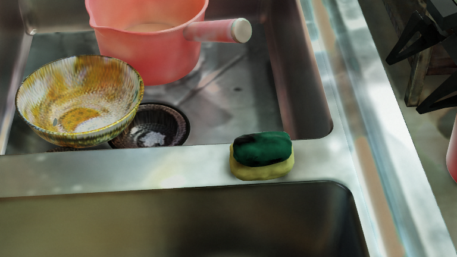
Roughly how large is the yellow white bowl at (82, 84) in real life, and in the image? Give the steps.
Real span ≈ 16.9 cm
Edges: (15, 101), (141, 101)
Span in pixels = 141 − 15 = 126 px
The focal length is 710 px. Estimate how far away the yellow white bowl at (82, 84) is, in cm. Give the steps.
Depth = focal length × real span ÷ span in pixels = 710 × 16.9 ÷ 126 = 95.2 cm
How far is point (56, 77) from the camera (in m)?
1.02
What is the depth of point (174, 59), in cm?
102.3
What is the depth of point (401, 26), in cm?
196.4
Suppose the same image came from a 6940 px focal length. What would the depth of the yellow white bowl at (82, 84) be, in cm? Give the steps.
Depth = focal length × real span ÷ span in pixels = 6940 × 16.9 ÷ 126 = 930.8 cm
